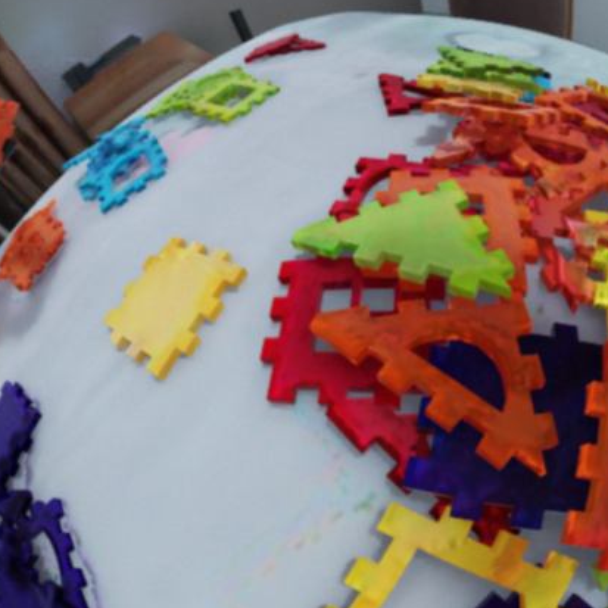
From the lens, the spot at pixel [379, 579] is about 5 cm away.
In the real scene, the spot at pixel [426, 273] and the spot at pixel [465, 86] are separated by 11 cm, point to point.
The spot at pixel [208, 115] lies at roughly 21 cm from the camera.
